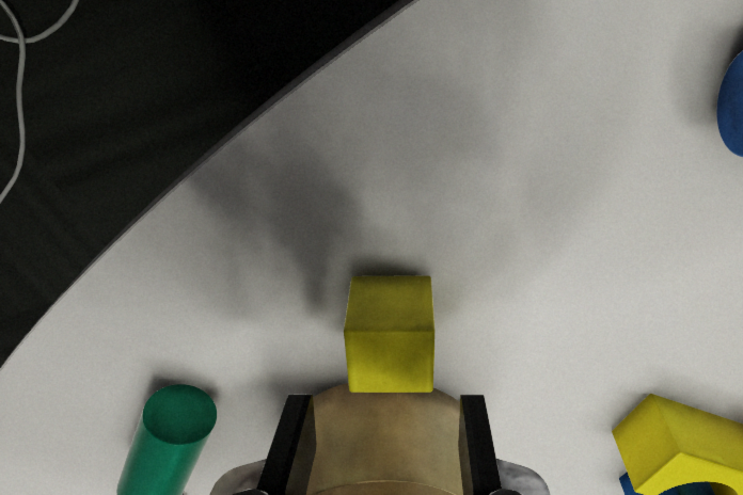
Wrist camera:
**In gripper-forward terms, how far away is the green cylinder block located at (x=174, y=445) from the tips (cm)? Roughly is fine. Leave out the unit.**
3

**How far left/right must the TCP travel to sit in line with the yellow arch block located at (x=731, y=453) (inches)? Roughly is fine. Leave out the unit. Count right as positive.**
6

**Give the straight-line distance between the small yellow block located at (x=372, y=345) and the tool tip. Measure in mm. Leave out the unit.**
22

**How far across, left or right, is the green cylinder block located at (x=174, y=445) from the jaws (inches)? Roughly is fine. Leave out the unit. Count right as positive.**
-3

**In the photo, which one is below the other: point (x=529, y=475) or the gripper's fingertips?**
point (x=529, y=475)

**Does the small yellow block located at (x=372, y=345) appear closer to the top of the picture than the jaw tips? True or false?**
true

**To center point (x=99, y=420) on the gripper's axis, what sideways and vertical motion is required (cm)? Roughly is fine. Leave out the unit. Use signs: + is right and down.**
-14, 5

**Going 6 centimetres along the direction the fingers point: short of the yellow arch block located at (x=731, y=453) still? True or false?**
false

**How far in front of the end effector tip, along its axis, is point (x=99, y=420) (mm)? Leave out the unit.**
60

